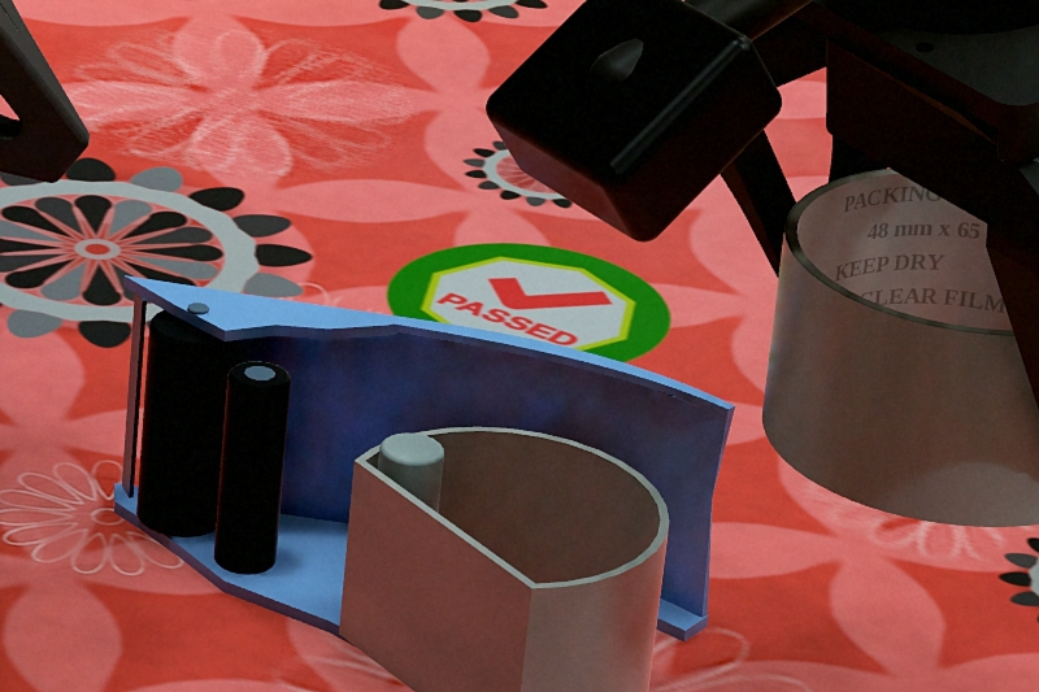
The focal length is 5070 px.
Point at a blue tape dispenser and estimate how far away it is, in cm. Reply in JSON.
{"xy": [448, 513], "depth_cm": 115.8}
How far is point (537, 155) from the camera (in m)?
0.989
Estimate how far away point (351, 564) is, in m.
1.141
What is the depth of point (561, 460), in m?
1.151
